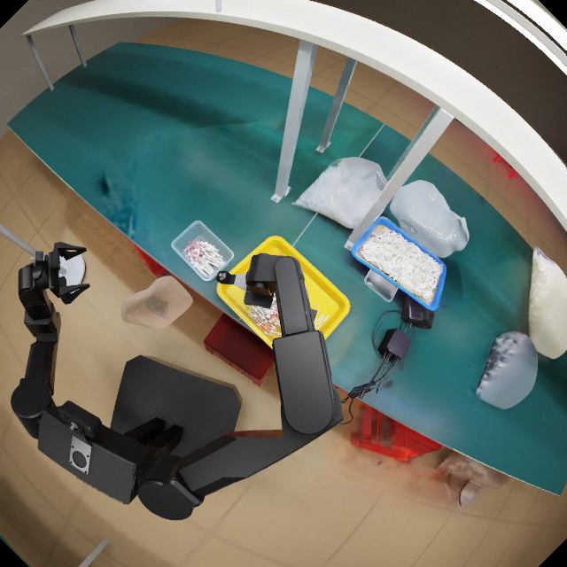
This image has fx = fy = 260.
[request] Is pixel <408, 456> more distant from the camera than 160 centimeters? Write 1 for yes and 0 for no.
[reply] 0
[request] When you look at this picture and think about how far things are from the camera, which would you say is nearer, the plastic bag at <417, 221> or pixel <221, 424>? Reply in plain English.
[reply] Comparing the plastic bag at <417, 221> with pixel <221, 424>, the nearer to the camera is the plastic bag at <417, 221>.
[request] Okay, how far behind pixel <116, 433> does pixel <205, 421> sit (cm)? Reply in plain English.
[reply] Pixel <205, 421> sits deeper in the scene than pixel <116, 433>, by 60.6 centimeters.
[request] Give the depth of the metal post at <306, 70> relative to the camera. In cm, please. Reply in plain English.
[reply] From the lens, the metal post at <306, 70> is about 43.2 centimeters away.
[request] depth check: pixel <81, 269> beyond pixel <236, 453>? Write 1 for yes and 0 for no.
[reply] 1
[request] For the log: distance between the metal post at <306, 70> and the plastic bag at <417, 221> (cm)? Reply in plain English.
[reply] In the real scene, the metal post at <306, 70> and the plastic bag at <417, 221> are separated by 62.0 centimeters, point to point.
